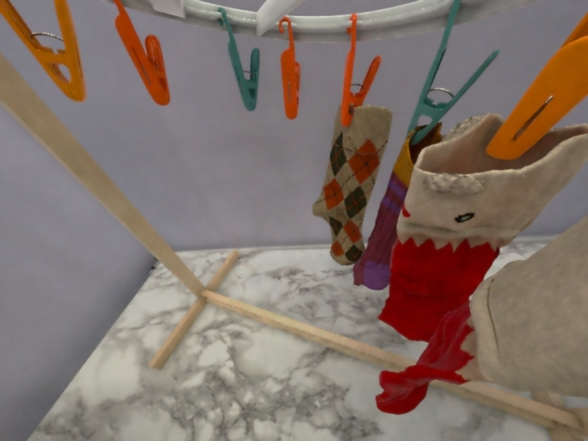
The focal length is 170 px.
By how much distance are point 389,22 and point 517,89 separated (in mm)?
298

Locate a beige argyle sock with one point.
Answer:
[354,166]

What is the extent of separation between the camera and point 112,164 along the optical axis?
36.9cm

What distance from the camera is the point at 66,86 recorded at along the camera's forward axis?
0.13 metres

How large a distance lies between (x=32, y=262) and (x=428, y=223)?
622 mm

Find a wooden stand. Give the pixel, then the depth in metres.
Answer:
[86,169], 0.199 metres

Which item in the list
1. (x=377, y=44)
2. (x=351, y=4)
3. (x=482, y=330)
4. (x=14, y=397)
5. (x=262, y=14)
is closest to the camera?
(x=482, y=330)

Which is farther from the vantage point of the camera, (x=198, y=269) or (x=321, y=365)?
(x=198, y=269)

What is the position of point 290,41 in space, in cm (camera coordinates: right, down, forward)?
(-0.3, -17.4, 16.8)

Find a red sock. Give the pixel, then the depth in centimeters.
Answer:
(539,292), 5.5 centimeters

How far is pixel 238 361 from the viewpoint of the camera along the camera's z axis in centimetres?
32.0

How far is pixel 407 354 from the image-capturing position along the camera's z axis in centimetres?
30.0

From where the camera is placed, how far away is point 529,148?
0.09 metres

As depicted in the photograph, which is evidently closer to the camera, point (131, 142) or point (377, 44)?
point (377, 44)

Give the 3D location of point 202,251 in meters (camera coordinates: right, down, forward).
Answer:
(-0.286, 0.097, 0.540)

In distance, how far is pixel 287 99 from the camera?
19.7 cm

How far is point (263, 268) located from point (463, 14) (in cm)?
47.9

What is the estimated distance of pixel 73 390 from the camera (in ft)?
1.04

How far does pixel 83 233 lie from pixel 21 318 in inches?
6.69

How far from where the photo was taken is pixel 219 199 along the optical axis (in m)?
0.42
